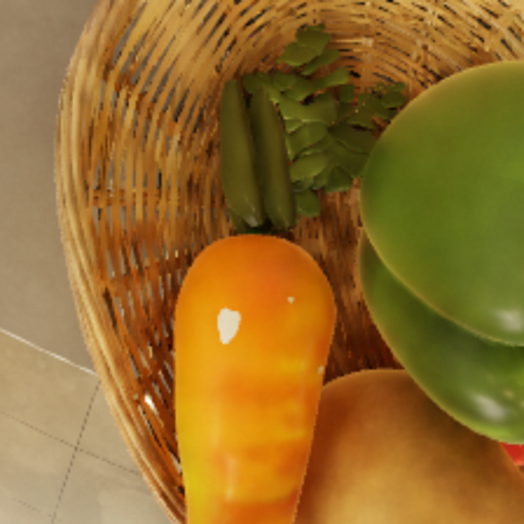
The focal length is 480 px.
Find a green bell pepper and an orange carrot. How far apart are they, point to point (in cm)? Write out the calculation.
Green bell pepper: pixel (480, 249), depth ≈ 6.7 cm
Orange carrot: pixel (228, 403), depth ≈ 9.9 cm
Difference in the image plane ≈ 4.9 cm
Depth difference = 9.9 - 6.7 = 3.2 cm
Distance = √(difference in the image plane² + depth difference²) = √(4.9² + 3.2²) = 5.9 cm
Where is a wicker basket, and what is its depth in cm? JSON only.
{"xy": [90, 136], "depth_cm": 9.4}
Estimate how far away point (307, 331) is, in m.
0.102
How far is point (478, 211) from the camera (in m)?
0.068
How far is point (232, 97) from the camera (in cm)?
11.6
